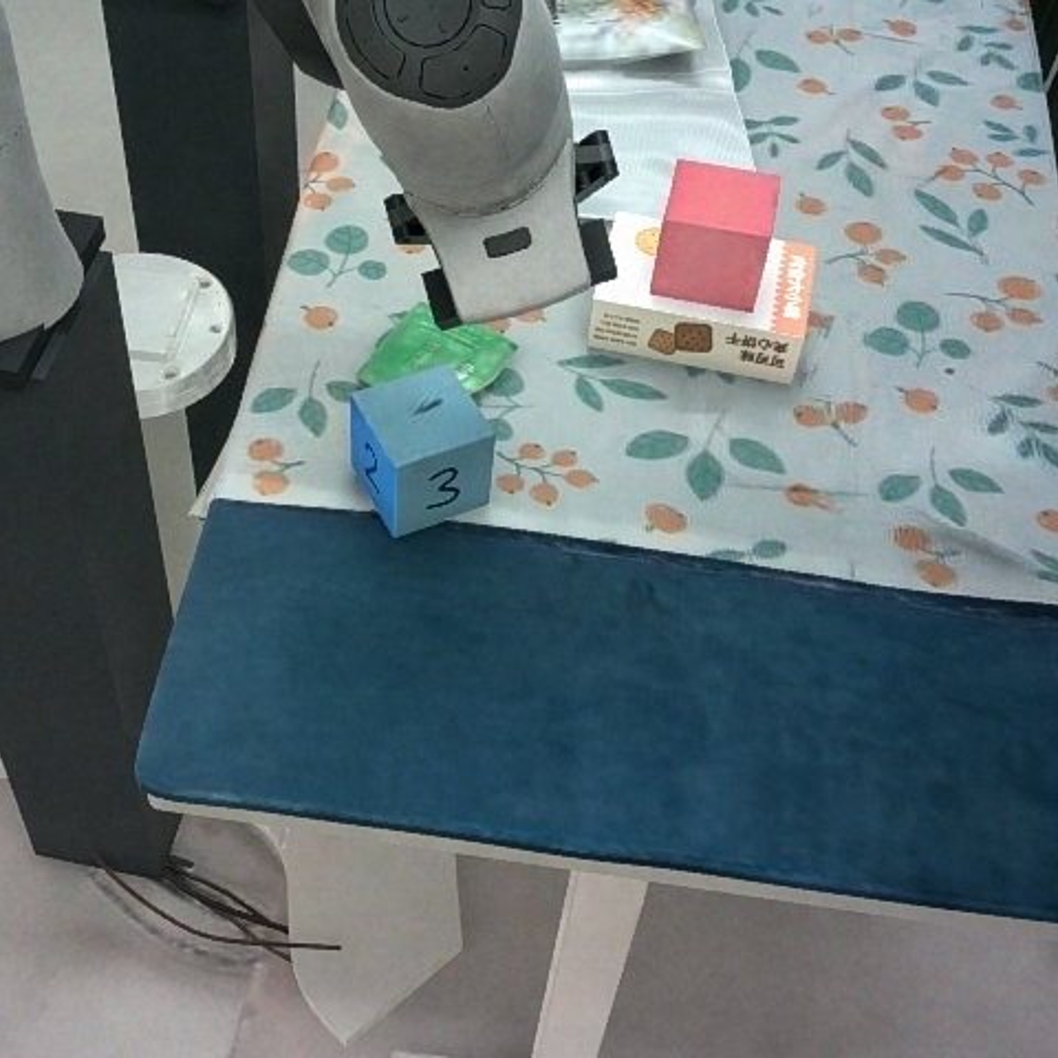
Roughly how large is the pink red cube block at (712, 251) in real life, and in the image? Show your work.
Physical span ≈ 9.3 cm
Edge pixels: (703, 303), (728, 167)
Span in the image = √((728 − 703)² + (303 − 167)²) = 138 px
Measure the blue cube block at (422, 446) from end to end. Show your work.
Physical span ≈ 9.4 cm
Edge pixels: (399, 377), (446, 517)
Span in the image = √((446 − 399)² + (517 − 377)²) = 148 px
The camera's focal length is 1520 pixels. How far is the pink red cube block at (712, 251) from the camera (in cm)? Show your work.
Depth = focal length × physical span ÷ span in the image = 1520 × 9.3 ÷ 138 = 102.4 cm
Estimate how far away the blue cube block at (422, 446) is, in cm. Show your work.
Depth = focal length × physical span ÷ span in the image = 1520 × 9.4 ÷ 148 = 96.5 cm
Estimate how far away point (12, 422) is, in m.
1.092
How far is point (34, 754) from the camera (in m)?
1.467
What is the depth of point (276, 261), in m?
1.651
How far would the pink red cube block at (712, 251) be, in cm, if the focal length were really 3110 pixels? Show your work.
Depth = focal length × physical span ÷ span in the image = 3110 × 9.3 ÷ 138 = 209.6 cm
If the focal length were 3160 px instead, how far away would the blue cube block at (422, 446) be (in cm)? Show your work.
Depth = focal length × physical span ÷ span in the image = 3160 × 9.4 ÷ 148 = 200.7 cm
